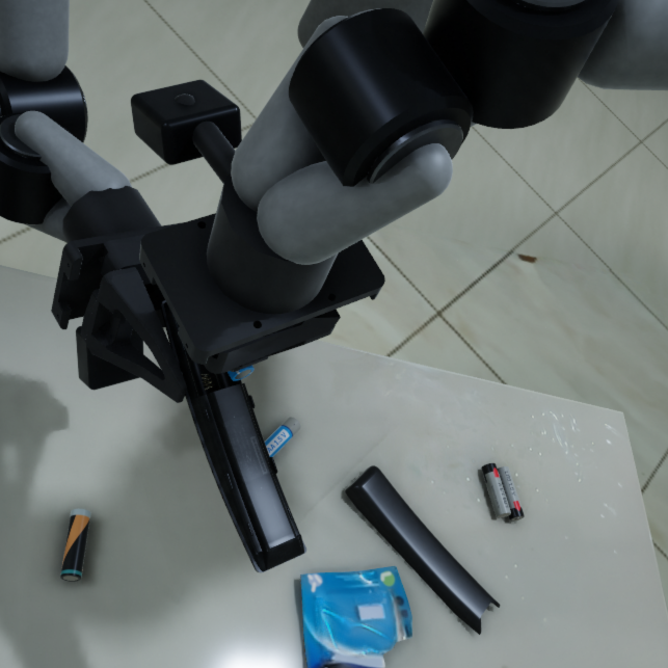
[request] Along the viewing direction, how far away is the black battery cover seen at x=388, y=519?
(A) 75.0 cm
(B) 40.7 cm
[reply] (A)
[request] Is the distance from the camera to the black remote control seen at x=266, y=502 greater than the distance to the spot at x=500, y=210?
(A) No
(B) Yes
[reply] (A)
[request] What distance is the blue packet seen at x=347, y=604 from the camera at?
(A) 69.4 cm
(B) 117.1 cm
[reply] (A)
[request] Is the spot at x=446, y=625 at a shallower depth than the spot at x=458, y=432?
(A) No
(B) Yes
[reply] (B)
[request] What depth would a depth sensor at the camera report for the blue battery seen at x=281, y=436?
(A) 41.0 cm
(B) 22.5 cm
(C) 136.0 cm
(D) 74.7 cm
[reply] (D)
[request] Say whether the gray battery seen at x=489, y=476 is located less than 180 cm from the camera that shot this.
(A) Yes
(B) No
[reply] (A)
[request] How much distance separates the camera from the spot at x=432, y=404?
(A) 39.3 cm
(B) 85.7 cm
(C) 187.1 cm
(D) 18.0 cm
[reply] (B)
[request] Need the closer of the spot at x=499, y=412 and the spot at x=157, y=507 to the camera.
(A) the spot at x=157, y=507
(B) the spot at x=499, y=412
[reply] (A)
